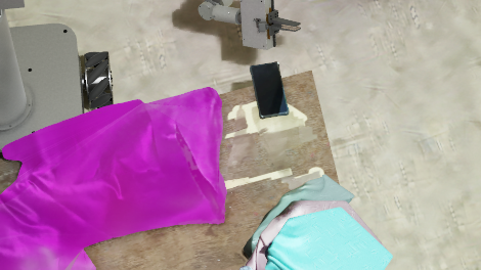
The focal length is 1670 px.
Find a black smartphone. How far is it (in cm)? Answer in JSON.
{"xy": [265, 76], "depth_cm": 460.6}
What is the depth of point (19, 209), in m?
4.364
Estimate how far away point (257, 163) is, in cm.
449.4
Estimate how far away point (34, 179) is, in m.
4.416
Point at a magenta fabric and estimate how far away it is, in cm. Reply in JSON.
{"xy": [76, 164], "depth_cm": 443.9}
